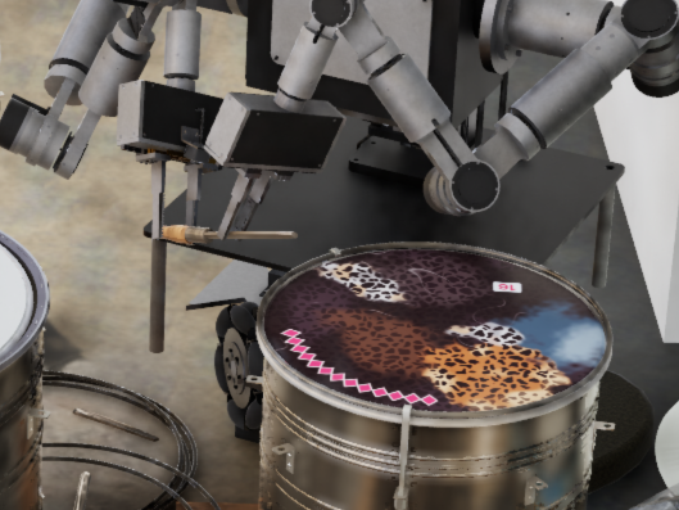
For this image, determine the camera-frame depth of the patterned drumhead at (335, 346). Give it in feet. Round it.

13 ft

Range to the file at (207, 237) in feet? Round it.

13 ft

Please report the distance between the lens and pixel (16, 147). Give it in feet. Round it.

14 ft

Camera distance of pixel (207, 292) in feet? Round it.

15 ft

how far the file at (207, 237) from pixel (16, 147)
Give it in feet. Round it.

1 ft

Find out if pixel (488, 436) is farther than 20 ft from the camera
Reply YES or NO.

NO

